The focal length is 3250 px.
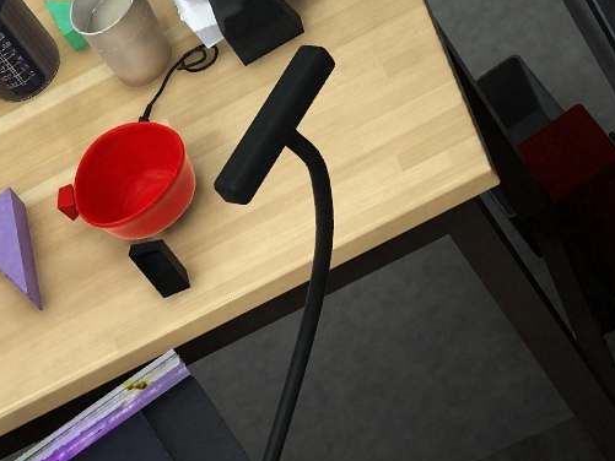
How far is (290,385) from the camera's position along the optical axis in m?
3.36

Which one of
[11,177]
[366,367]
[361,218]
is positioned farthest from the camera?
[366,367]

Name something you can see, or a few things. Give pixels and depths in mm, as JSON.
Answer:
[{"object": "beige cup", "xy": [111, 14], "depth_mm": 3772}, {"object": "dark water bottle", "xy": [5, 48], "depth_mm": 3791}, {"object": "purple triangle block", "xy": [0, 240], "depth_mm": 3698}, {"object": "red bowl", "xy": [122, 164], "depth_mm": 3689}]

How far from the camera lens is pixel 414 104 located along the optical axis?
3.60 m

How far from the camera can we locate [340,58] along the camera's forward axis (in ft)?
12.10

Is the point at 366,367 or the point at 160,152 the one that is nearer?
the point at 160,152

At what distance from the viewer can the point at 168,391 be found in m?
3.57

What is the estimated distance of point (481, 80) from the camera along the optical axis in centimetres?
480.6

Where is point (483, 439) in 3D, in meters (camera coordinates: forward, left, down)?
(4.589, -0.247, 0.295)

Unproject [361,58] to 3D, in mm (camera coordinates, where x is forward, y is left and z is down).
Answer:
(3676, -61, -195)

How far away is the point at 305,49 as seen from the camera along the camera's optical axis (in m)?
3.07

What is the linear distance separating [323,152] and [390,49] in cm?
14.7

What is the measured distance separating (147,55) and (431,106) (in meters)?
0.37

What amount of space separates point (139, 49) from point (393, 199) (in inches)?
15.58

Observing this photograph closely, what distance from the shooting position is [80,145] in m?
3.79

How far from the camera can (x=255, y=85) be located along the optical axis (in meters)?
3.72

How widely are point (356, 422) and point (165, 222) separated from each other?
1137 millimetres

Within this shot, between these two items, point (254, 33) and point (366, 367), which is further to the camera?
point (366, 367)
